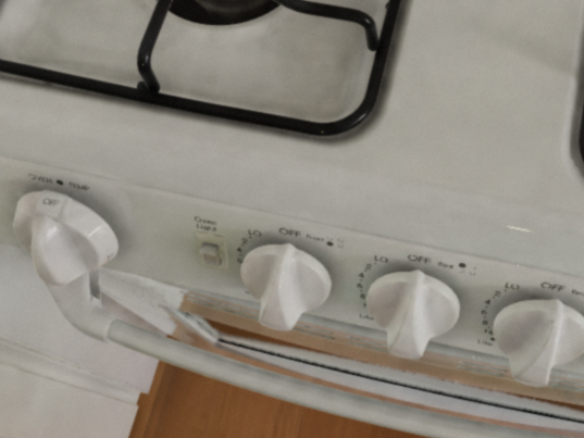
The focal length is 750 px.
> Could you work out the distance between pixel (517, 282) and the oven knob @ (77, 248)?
About 243 millimetres apart.
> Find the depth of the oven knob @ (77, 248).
The depth is 439 millimetres.
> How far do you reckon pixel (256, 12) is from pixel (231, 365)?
I'd say 230 millimetres.
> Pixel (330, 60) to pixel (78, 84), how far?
~136 millimetres
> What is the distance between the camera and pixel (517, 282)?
It's about 385 millimetres away.
